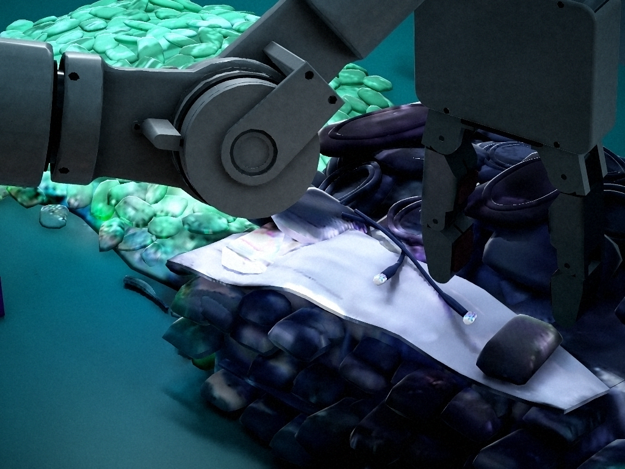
### Would you say the dark blue cable seen at (x=457, y=308) sits under 90 cm away from the camera?
No

### Along the camera's depth axis, how much farther is the small translucent block seen at (x=57, y=220) than the rounded rectangular block seen at (x=510, y=347) in cm?
47 cm

### Camera distance of the spot at pixel (x=199, y=332) in cm?
201 cm

### How much is the distance from the small translucent block seen at (x=57, y=220) to the dark blue cable seen at (x=457, y=308) in cm?
58 cm

### Depth reading at the spot at pixel (x=340, y=327) in cm?
191 cm

